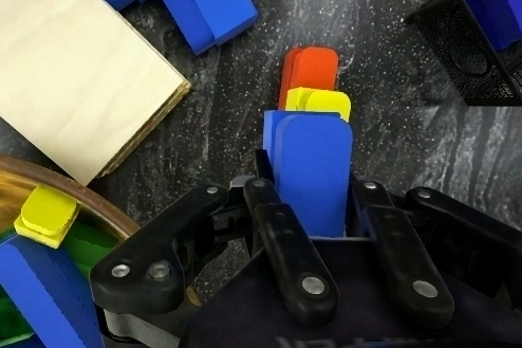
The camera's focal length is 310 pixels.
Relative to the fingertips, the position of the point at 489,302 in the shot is lower.
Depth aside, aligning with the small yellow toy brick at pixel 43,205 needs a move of 16 centimetres to the left and 4 centimetres down.
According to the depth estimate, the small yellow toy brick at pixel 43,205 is 21 centimetres from the camera.
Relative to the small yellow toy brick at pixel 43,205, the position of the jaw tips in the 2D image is higher.
